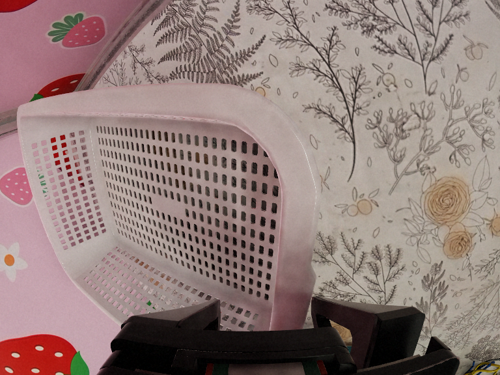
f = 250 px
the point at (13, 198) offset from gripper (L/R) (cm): left 39.6
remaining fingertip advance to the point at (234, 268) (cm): 11.7
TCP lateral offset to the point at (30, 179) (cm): left 29.2
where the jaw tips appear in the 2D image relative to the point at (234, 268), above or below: below
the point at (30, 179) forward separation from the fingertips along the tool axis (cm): 10.4
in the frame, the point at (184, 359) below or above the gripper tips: below
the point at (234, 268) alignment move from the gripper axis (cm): left 2.6, then down 1.7
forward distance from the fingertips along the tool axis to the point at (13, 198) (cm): 14.8
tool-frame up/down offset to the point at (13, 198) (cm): up 5.0
